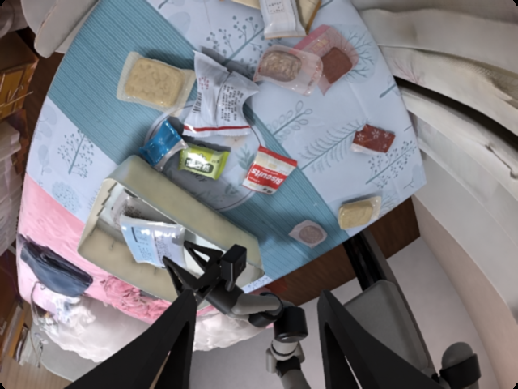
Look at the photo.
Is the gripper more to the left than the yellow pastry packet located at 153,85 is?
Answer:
No
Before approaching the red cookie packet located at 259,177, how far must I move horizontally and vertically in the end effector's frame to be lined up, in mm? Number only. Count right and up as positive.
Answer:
2, -61
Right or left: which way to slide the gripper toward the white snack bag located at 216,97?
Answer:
left
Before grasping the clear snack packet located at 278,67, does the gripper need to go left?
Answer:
No
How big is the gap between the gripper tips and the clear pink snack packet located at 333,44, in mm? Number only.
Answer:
316
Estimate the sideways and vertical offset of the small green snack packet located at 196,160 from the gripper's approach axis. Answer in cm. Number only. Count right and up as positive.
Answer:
-9.6, -2.0
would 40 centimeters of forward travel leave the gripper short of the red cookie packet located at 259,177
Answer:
No
